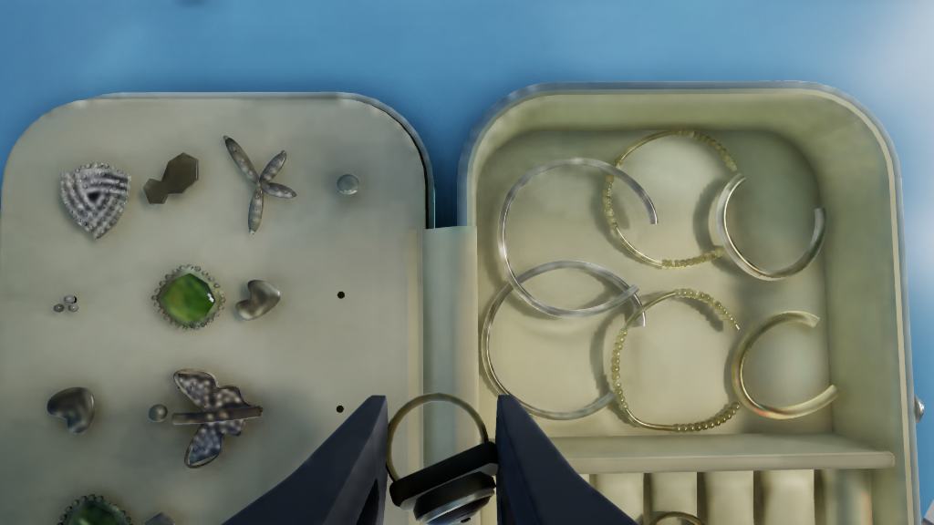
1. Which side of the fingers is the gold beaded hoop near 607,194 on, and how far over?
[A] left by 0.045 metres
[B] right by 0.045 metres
[B] right by 0.045 metres
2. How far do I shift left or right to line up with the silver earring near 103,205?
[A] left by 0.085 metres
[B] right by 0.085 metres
[A] left by 0.085 metres
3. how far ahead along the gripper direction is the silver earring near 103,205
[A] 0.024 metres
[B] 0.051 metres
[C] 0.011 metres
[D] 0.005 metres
[B] 0.051 metres
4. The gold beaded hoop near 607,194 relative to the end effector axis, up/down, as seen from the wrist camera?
up by 0.019 metres
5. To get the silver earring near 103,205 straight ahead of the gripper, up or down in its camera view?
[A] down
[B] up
[B] up
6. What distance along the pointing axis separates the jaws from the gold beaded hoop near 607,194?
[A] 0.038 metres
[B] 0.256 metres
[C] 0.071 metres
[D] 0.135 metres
[C] 0.071 metres
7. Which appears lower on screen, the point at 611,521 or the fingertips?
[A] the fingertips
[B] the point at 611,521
[B] the point at 611,521
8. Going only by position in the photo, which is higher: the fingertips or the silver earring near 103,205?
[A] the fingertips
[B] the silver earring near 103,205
[B] the silver earring near 103,205
